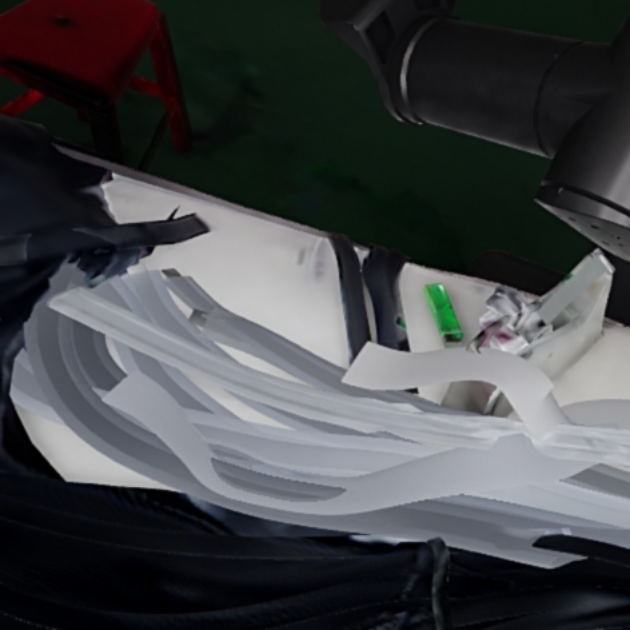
Query: Which has the lower depth value, the surface at (x=573, y=589) or the surface at (x=12, y=223)?
(1) the surface at (x=573, y=589)
(2) the surface at (x=12, y=223)
Result: 1
Query: The black straps at (x=385, y=286) or the translucent grey strips at (x=347, y=407), farther from camera?
(1) the black straps
(2) the translucent grey strips
Result: 1
Query: From the camera, how far is the surface at (x=59, y=212)?
(1) 27.5 centimetres
(2) 59.2 centimetres
(3) 40.4 centimetres
(4) 86.8 centimetres
Result: 4
Query: For this photo, is the green lighter at (x=441, y=317) or the red plastic stool at (x=76, y=51) closer to the camera?
(1) the green lighter
(2) the red plastic stool
Result: 1
Query: Give the depth of the surface at (x=465, y=399) relative to the camera.
(1) 35.5 centimetres
(2) 16.1 centimetres
(3) 7.3 centimetres
(4) 78.0 centimetres
Result: 4
Query: Which has the larger distance to the camera, the surface at (x=618, y=120) or the surface at (x=354, y=318)?
(1) the surface at (x=354, y=318)
(2) the surface at (x=618, y=120)
Result: 1
